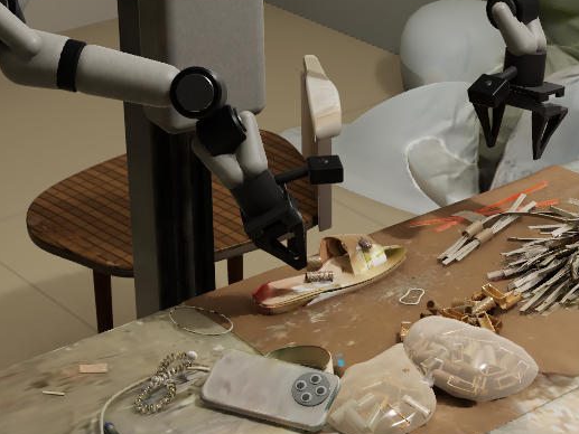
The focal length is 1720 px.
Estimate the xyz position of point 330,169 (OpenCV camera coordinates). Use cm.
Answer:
(5.1, -5.8, 210.9)

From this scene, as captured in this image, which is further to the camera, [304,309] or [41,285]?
[41,285]

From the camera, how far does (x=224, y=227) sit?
10.028 ft

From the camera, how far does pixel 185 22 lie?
2.398 metres

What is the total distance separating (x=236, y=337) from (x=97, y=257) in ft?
2.934

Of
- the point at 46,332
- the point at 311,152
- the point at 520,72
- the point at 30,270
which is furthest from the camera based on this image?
the point at 30,270

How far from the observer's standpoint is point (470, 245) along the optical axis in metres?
2.339

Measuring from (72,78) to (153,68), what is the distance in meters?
0.101

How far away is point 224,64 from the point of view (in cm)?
245.6

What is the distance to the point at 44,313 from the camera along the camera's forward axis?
3679mm

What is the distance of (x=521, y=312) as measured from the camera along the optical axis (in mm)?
2186

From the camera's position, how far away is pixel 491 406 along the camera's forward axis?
1979 millimetres

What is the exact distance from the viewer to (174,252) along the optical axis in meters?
2.674

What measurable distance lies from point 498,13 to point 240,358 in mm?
631

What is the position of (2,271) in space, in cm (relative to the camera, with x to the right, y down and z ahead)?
(-64.7, 12.2, 386.2)

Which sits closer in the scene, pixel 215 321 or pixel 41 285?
pixel 215 321

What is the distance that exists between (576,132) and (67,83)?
1.751 meters
